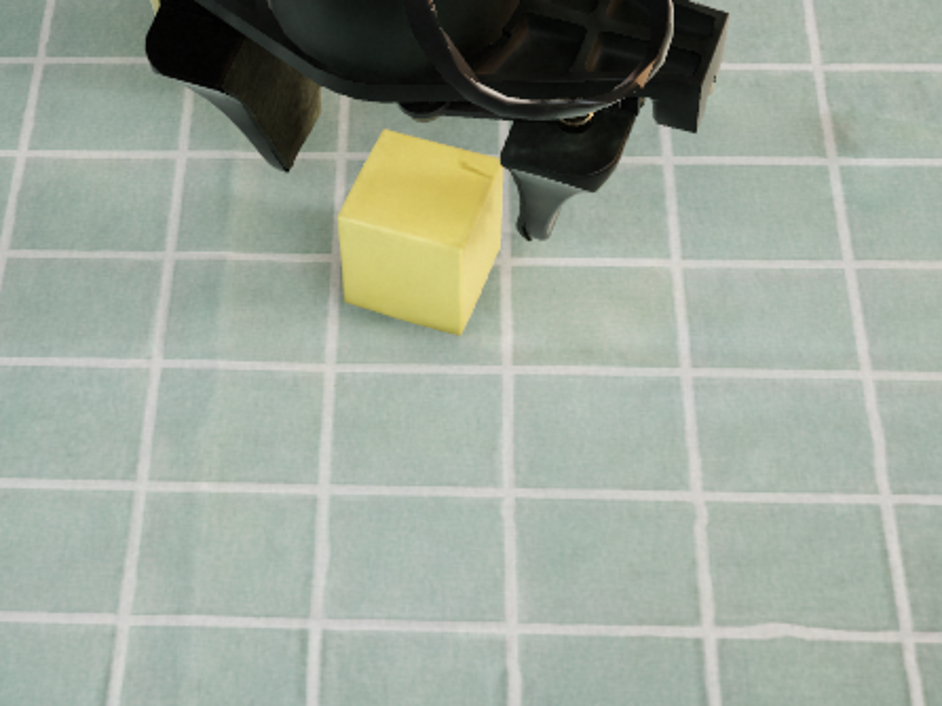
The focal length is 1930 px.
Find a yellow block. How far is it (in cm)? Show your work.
Pixel: (423, 263)
Edge pixels: (394, 316), (444, 143)
Span in the image = √((444 - 394)² + (316 - 143)²) = 180 px
Physical span ≈ 4.8 cm
Depth = focal length · physical span / span in the image = 1930 · 4.8 / 180 = 51.5 cm
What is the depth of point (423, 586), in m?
0.472
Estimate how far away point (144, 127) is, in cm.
57.1
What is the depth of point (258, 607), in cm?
47.0
